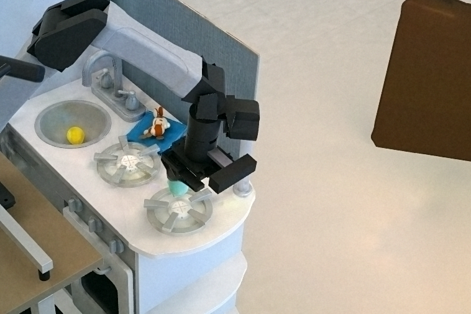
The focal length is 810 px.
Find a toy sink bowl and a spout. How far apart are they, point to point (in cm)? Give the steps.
Toy sink bowl: pixel (93, 125), depth ≈ 183.8 cm
Spout: pixel (85, 73), depth ≈ 171.4 cm
Difference across the image ≈ 11.1 cm
Depth difference = 183.8 - 171.4 = 12.4 cm
Distance = sqrt(difference across the image^2 + depth difference^2) = sqrt(11.1^2 + 12.4^2) = 16.6 cm
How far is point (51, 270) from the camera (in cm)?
136.3
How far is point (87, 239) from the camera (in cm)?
169.5
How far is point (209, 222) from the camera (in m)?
1.614
